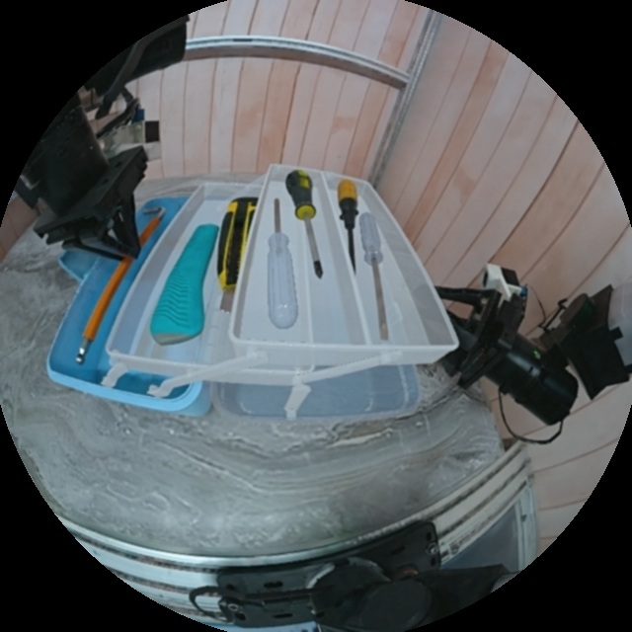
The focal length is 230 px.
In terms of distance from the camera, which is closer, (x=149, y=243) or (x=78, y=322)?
(x=78, y=322)

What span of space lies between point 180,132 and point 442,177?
65.5cm

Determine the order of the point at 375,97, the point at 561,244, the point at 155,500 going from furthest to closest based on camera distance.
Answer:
the point at 375,97 > the point at 561,244 > the point at 155,500

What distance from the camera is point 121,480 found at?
0.357 feet

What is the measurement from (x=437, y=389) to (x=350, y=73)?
71.0 centimetres

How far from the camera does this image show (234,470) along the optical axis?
0.493 feet

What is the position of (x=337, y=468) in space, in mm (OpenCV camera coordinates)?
(19, 136, 169)

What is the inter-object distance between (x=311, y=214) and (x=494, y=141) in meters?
0.390

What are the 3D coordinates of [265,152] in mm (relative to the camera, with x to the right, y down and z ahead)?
(-138, -444, 492)

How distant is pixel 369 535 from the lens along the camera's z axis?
0.130 metres

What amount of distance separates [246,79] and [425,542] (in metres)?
0.854

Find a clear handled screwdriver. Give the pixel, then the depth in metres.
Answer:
(281,317), 0.108 metres

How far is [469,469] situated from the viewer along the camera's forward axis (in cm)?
18.0

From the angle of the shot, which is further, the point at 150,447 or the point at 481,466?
the point at 481,466

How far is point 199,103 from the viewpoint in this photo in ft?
1.084

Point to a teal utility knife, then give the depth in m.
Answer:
[175,319], 0.121 m

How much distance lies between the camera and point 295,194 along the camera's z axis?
187 mm

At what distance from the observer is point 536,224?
19.9 cm

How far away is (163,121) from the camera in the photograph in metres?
0.334

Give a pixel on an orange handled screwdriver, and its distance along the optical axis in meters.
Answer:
(348, 193), 0.206 meters
